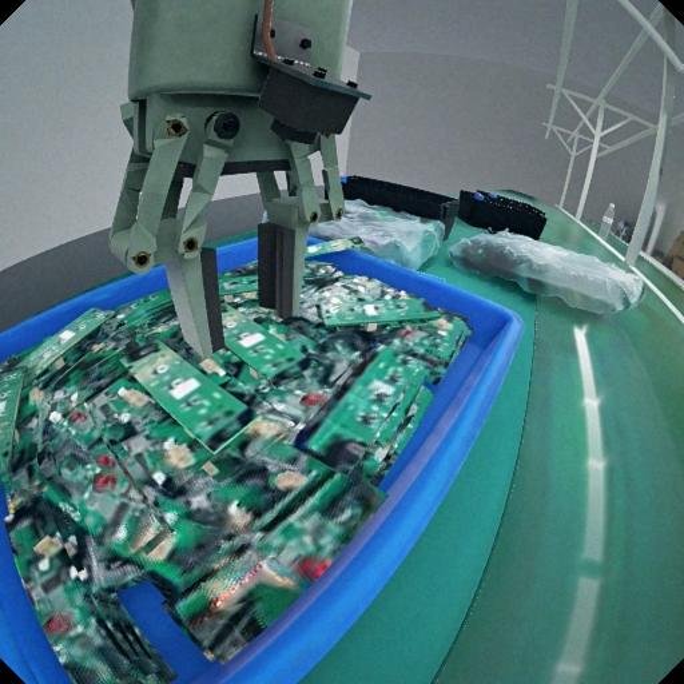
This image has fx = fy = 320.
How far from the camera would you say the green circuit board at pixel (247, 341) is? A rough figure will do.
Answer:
Depth: 17 cm.
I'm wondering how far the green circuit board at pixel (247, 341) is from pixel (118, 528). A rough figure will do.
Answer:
Around 11 cm, point to point.
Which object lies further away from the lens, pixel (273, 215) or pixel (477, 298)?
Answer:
Pixel (477, 298) is farther.
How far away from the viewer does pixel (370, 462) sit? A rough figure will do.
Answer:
Approximately 12 cm.
